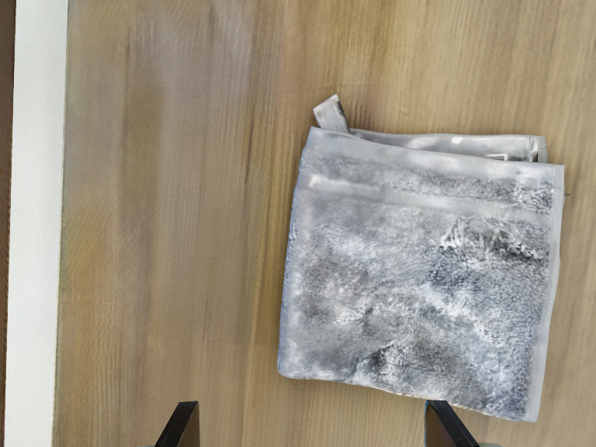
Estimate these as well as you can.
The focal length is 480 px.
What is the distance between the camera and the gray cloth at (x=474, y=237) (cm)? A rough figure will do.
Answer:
31 centimeters
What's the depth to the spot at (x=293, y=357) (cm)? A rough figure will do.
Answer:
33 centimeters
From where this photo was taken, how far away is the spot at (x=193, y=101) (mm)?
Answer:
351 millimeters
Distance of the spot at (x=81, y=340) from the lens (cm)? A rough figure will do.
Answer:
39 centimeters
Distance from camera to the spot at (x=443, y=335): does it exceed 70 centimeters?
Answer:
nope
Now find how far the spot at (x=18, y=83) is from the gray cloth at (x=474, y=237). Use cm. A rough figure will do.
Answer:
120 centimeters
